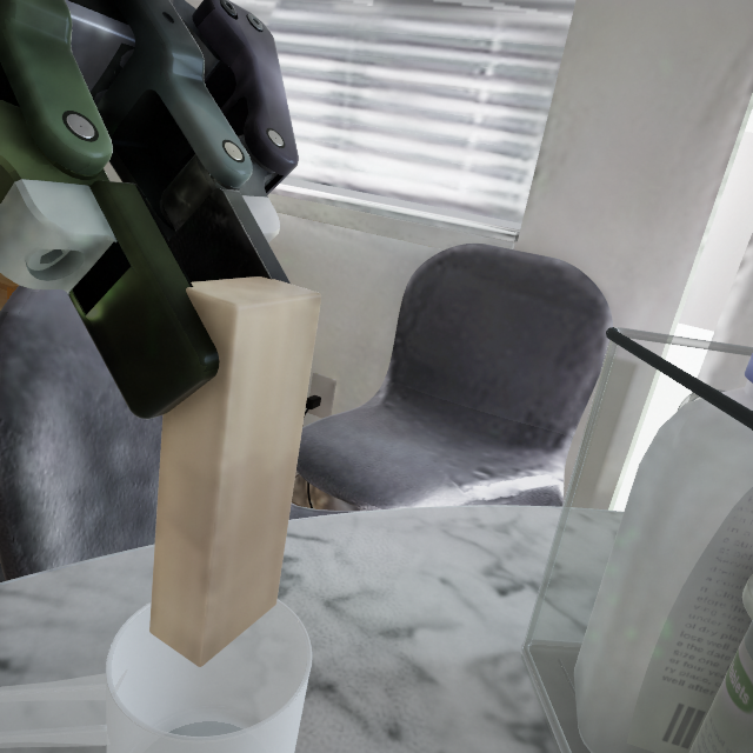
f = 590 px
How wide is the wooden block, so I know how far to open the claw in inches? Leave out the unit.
1.1

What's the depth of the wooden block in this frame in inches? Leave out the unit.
4.7

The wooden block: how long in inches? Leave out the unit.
3.1

